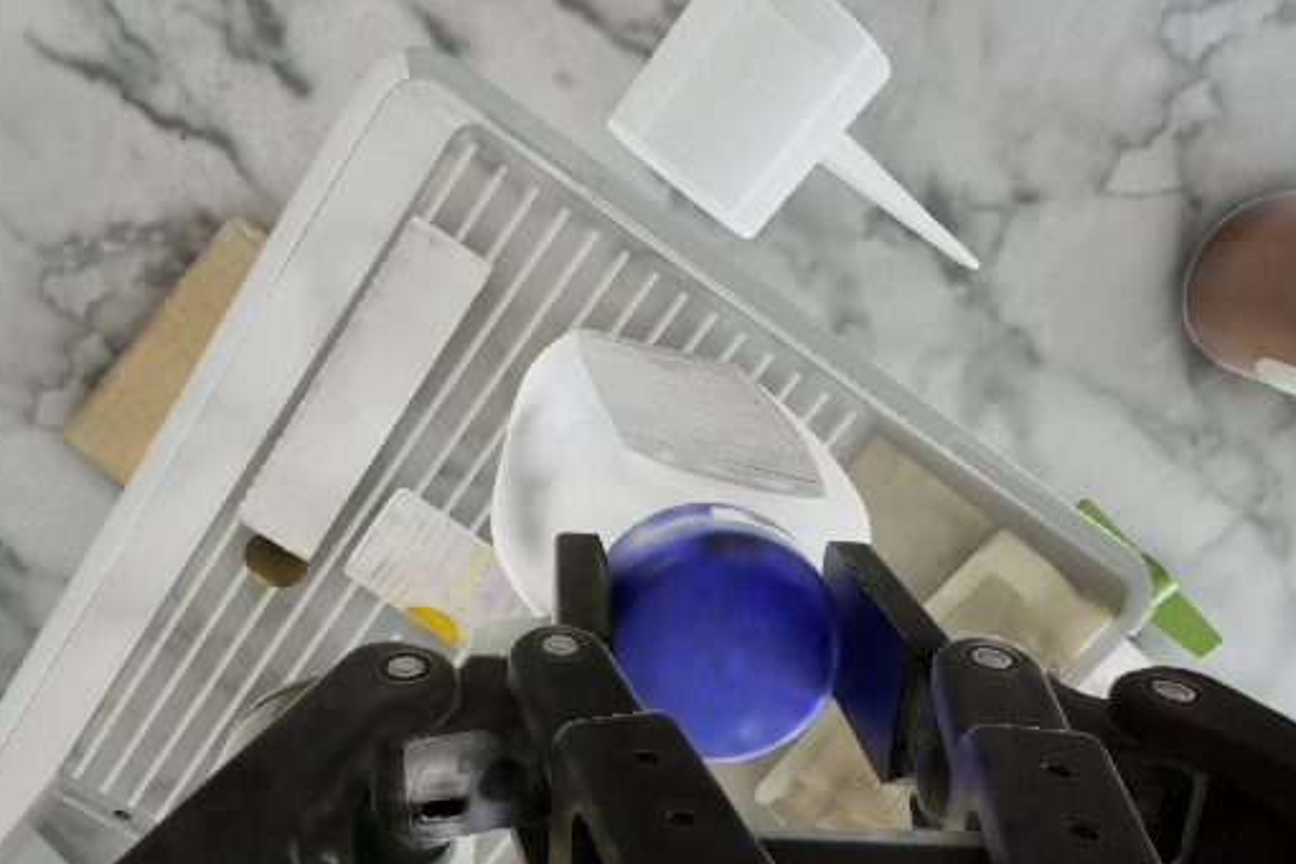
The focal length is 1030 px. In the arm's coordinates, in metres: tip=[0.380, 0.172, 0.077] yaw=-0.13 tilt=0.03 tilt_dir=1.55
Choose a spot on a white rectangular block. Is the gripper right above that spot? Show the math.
White rectangular block: pixel (296, 491)
Where the gripper would land: (635, 410)
Gap right in the image ≈ -0.091 m
Gap up in the image ≈ -0.022 m
Image right, in the arm's axes = (cos(yaw), sin(yaw)) = (cos(-0.13), sin(-0.13)) = (0.992, -0.130)
Image up, in the arm's axes = (-sin(yaw), cos(yaw)) = (0.130, 0.992)
Move = gap right · image right + gap up · image up = -0.091 · (0.992, -0.130) + (-0.022) · (0.130, 0.992) = (-0.093, -0.010) m
New position = tip + move = (0.380, 0.172) + (-0.093, -0.010) = (0.287, 0.162) m
Distance to move = √((-0.093)² + (-0.010)²) = 0.094 m
Lined up (within 0.02 m)? 0.094 ≥ 0.02, so no
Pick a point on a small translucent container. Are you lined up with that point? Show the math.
Small translucent container: pixel (768, 87)
Where the gripper would land: (635, 410)
Gap right in the image ≈ 0.019 m
Gap up in the image ≈ 0.081 m
Image right, in the arm's axes = (cos(yaw), sin(yaw)) = (cos(-0.13), sin(-0.13)) = (0.992, -0.130)
Image up, in the arm's axes = (-sin(yaw), cos(yaw)) = (0.130, 0.992)
Move = gap right · image right + gap up · image up = 0.019 · (0.992, -0.130) + 0.081 · (0.130, 0.992) = (0.029, 0.078) m
New position = tip + move = (0.380, 0.172) + (0.029, 0.078) = (0.409, 0.250) m
Distance to move = √(0.029² + 0.078²) = 0.083 m
Lined up (within 0.02 m)? 0.083 ≥ 0.02, so no
